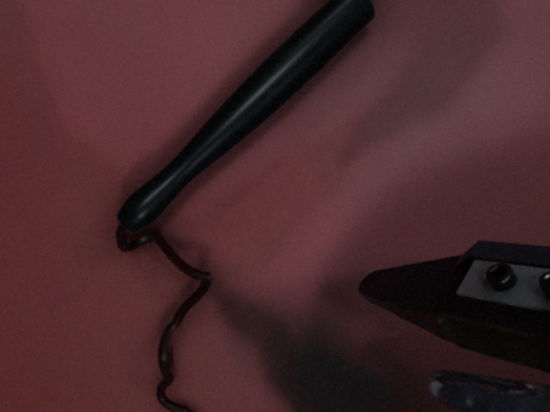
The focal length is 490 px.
Determine whether the black handle at pixel x=279, y=68 is located at a distance greater than 40 centimeters from the camera. Return JSON.
Answer:
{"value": false}
Which one is deeper in the image, the point at x=338, y=66 or the point at x=370, y=299? Return JSON.
Answer:
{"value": "point at x=338, y=66"}
How far off is the dark brown jump rope at pixel x=192, y=272 from whoever took this picture in cm? Return JSON.
Answer:
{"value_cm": 22.4}
Say the depth of the point at x=56, y=254. [cm] Return JSON.
Answer:
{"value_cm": 23.0}
Estimate how far from the lens the point at x=8, y=190 is. [cm] Return JSON.
Answer:
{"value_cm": 22.1}
